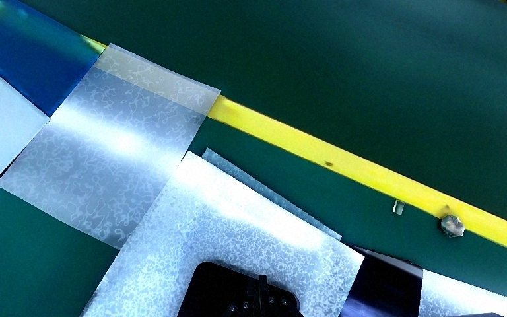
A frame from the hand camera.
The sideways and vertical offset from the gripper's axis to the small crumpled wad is 280 millimetres right and 22 millimetres up.
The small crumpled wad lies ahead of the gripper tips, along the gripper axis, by 64 millimetres.
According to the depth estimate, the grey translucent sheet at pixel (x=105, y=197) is 233 millimetres from the camera.
